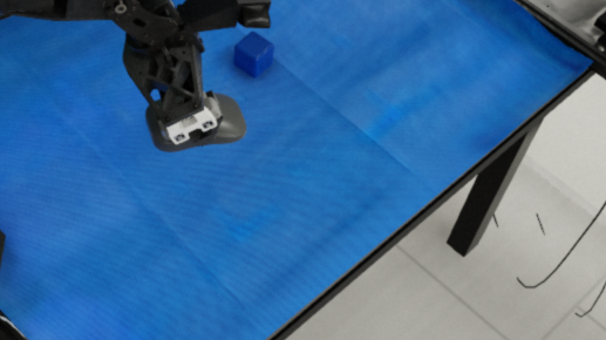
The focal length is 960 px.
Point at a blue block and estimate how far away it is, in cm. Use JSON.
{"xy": [250, 61], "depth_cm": 127.8}
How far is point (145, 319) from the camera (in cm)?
110.5
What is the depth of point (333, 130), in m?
1.264
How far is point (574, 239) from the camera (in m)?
2.082
